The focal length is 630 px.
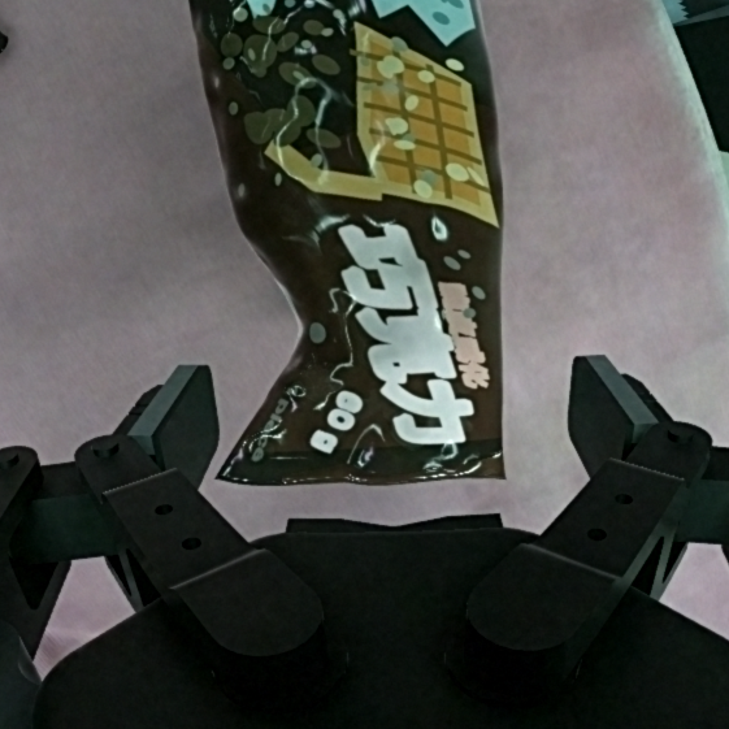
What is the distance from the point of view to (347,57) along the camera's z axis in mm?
156

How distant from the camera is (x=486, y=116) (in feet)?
0.581

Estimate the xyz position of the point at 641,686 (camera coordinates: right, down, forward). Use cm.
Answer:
(2.8, 3.5, 5.7)

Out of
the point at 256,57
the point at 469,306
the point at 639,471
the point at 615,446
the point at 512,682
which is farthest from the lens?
the point at 469,306

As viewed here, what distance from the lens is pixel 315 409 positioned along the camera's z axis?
188 mm

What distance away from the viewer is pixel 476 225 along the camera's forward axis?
7.13 inches

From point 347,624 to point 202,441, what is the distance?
0.257ft

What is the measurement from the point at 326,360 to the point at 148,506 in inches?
4.16

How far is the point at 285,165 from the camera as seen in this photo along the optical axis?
160 mm

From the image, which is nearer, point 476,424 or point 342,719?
point 342,719

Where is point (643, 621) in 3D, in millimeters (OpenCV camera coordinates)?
(32, 31, 66)

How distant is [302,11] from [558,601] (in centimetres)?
15.4

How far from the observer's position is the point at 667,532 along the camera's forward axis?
0.269 feet

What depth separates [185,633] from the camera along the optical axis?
6.9cm

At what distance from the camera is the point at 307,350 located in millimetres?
187

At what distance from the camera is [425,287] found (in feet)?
0.597

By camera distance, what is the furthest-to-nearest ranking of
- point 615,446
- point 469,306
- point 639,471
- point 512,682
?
point 469,306
point 615,446
point 639,471
point 512,682

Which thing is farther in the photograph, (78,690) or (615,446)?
(615,446)

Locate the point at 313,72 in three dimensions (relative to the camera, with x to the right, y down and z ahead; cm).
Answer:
(-1.4, -7.6, 15.3)

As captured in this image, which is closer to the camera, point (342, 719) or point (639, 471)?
point (342, 719)

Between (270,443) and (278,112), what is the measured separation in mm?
92

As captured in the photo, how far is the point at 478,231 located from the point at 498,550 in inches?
4.77

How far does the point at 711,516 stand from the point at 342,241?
0.374ft
